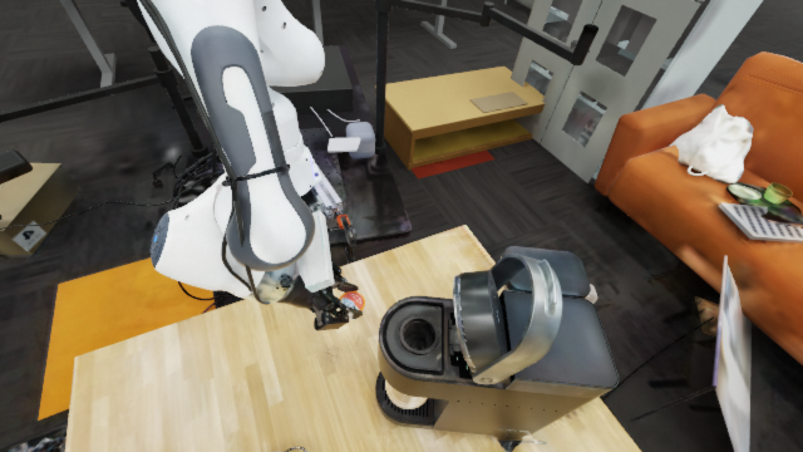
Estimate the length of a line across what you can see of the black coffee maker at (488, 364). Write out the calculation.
Physical span ≈ 26.6 cm
Opposite edges: (417, 396), (598, 316)
Span in pixels = √((598 − 417)² + (396 − 316)²) = 198 px
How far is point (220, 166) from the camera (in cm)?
104.6
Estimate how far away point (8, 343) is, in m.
1.38
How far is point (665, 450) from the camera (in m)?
1.30
